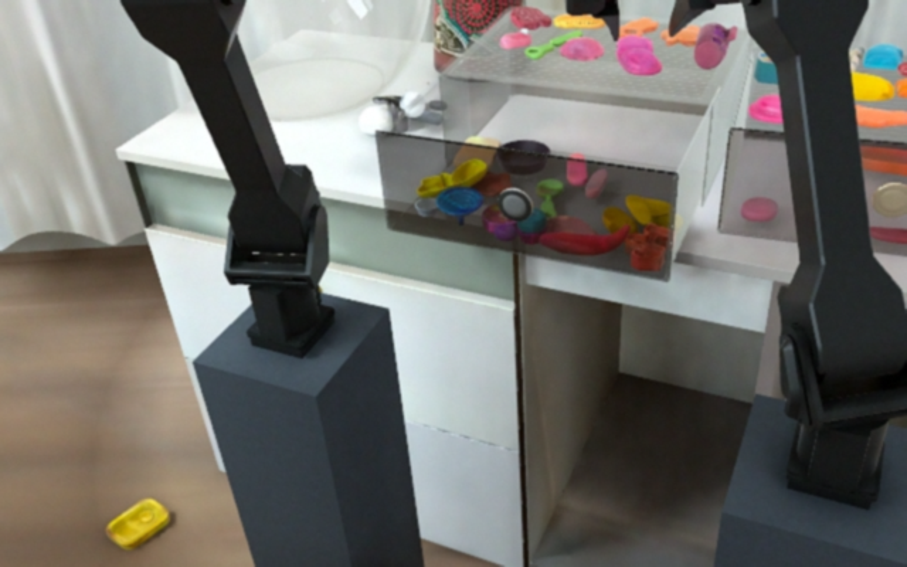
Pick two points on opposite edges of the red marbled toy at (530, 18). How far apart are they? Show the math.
Physical size ≈ 5.1 cm
Edges: (510, 18), (549, 18)
Size in the image = 549 − 510 = 39 px
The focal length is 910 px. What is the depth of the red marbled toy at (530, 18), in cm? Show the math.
Distance from the camera = focal length × physical size / size in the image = 910 × 5.1 / 39 = 119.0 cm
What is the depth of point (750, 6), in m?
0.656
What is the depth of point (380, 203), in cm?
111.2
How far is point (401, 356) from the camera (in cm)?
125.7
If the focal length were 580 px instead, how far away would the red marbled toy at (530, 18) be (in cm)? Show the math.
Distance from the camera = focal length × physical size / size in the image = 580 × 5.1 / 39 = 75.8 cm
